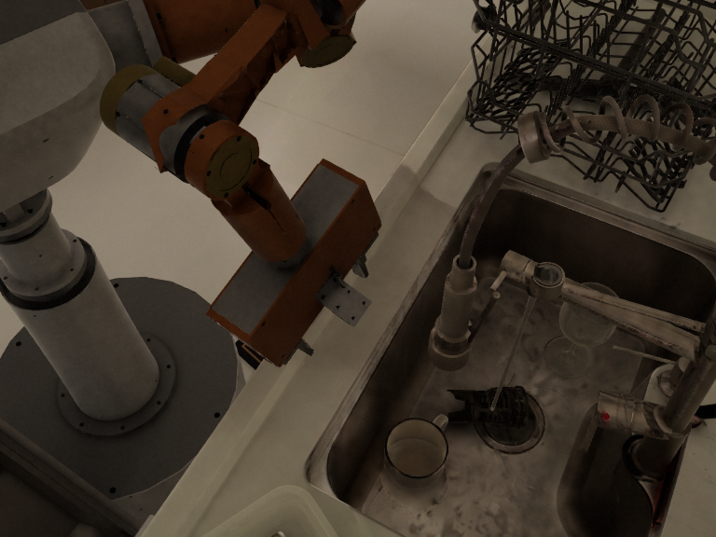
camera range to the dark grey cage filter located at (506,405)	1.164 meters.
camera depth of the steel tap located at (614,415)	0.829 meters.
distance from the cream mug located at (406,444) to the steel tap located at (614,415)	0.327 meters.
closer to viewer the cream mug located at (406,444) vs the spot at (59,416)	The cream mug located at (406,444).
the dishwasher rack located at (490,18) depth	1.067 meters.
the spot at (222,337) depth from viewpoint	1.599 meters.
